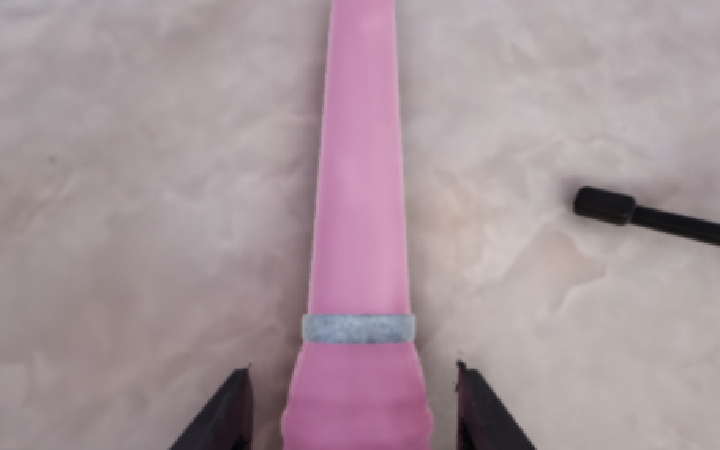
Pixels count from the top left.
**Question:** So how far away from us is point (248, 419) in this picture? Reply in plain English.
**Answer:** Its depth is about 10.5 cm.

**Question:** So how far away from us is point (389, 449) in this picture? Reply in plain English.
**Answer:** Its depth is about 8.6 cm.

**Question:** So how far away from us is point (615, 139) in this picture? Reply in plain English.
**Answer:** Its depth is about 14.6 cm.

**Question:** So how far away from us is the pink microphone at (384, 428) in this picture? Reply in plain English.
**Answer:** Its depth is about 8.7 cm.

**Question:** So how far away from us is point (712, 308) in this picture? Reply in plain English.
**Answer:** Its depth is about 13.0 cm.

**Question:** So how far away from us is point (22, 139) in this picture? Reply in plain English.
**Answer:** Its depth is about 15.4 cm.

